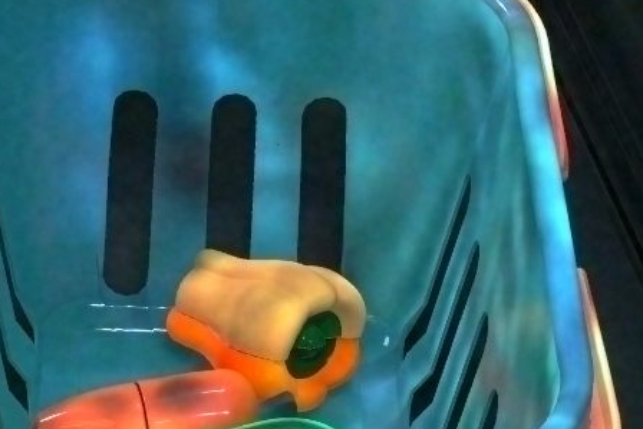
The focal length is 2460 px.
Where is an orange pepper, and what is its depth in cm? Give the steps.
Location: (246, 312)
Opposite edges: (175, 304), (358, 351)
Span in the image = sqrt((358 - 175)**2 + (351 - 304)**2) = 189 px
Actual span ~ 6.1 cm
Depth = focal length * actual span / span in the image = 2460 * 6.1 / 189 = 79.4 cm
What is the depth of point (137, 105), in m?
0.913
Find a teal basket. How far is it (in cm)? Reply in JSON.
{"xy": [6, 75], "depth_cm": 75.9}
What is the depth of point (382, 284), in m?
0.814
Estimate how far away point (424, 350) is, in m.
0.782
